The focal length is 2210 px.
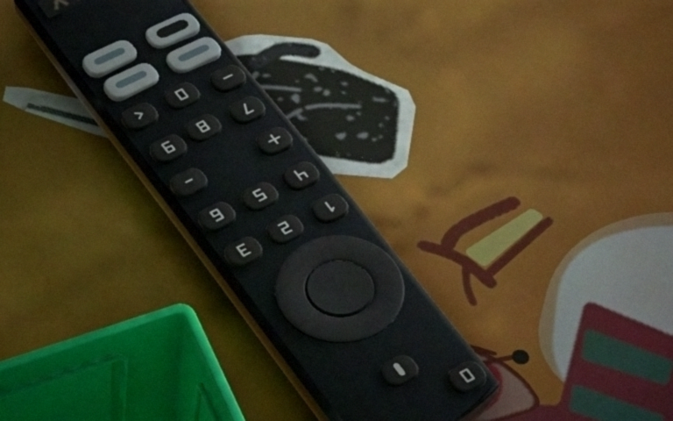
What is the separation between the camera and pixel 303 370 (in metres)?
0.468

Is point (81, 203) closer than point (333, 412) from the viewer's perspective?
No

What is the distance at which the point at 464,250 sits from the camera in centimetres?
50.8

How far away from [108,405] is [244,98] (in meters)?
0.102

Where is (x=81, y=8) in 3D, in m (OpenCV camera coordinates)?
(-0.061, -0.048, 0.525)

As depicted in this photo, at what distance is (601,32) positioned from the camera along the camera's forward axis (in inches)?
21.61

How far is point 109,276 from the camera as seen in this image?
498 millimetres

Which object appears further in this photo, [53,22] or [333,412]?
[53,22]

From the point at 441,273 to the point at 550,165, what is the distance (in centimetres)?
4.2

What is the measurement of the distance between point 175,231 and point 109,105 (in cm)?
3.3

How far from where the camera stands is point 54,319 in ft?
1.610

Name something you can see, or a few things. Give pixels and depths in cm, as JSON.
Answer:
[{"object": "black remote control", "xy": [201, 108], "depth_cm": 50.8}]

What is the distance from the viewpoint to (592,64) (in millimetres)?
543

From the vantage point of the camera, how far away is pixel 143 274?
0.499m

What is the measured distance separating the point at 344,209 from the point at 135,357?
8.2 cm

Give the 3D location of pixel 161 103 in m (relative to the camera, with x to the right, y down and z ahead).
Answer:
(-0.040, -0.025, 0.508)

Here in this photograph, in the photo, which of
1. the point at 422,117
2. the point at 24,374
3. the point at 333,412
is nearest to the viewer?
the point at 24,374

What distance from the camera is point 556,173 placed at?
0.522 m
